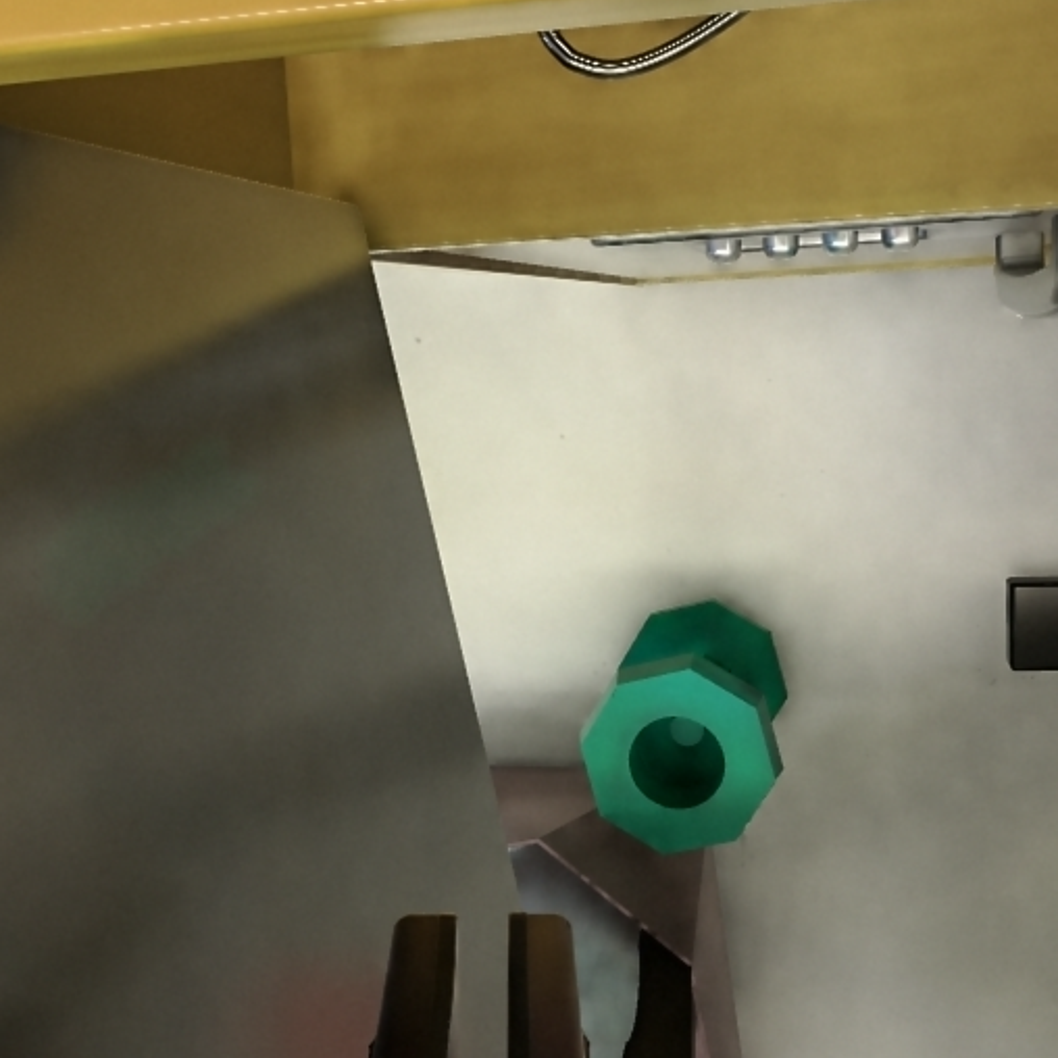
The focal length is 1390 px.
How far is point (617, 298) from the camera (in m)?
1.09
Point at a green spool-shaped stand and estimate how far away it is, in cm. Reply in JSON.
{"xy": [711, 754], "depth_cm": 97.8}
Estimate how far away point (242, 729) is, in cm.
23.8
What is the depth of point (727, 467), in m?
1.09
